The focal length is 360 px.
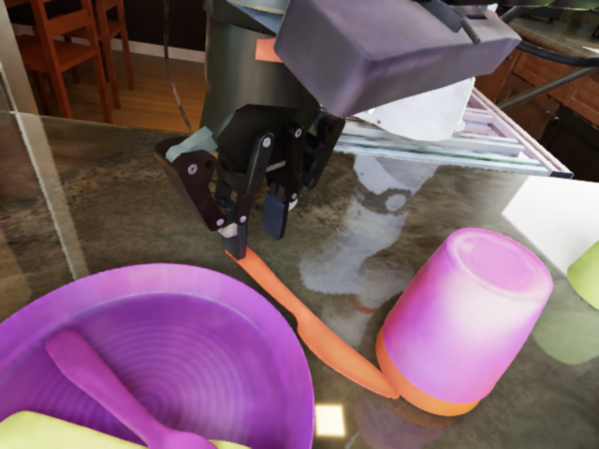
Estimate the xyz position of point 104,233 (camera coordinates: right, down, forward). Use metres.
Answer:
(-0.163, 0.007, 0.303)

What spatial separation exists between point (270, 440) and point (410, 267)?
0.19 metres

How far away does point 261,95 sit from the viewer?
18.2cm

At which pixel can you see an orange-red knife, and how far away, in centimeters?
(306, 319), 26.1 centimeters

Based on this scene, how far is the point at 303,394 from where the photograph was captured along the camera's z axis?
0.21 m

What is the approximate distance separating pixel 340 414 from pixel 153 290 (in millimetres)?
151

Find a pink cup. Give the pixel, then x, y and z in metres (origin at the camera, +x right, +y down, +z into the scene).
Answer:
(450, 319), at (0.079, 0.050, 0.189)

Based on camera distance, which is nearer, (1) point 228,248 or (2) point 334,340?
(2) point 334,340

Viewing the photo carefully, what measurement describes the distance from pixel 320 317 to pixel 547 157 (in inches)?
21.89

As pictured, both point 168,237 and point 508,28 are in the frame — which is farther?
point 168,237

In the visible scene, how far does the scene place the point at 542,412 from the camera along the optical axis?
0.780ft

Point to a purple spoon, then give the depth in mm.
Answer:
(80, 368), 204 mm

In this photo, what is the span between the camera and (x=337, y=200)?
39.3 centimetres

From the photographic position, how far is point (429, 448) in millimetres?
210

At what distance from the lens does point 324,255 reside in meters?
0.32

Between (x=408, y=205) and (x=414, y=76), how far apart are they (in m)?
0.29

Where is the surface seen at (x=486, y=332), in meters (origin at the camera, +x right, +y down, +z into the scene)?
(0.094, 0.054, 0.182)

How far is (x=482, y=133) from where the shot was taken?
738mm

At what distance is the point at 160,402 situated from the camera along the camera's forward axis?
20.4 centimetres

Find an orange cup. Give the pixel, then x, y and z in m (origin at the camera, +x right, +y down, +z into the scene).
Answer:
(383,354), at (0.056, 0.087, 0.242)

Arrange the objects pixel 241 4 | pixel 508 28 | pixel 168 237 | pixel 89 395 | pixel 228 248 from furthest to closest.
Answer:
1. pixel 168 237
2. pixel 228 248
3. pixel 89 395
4. pixel 508 28
5. pixel 241 4
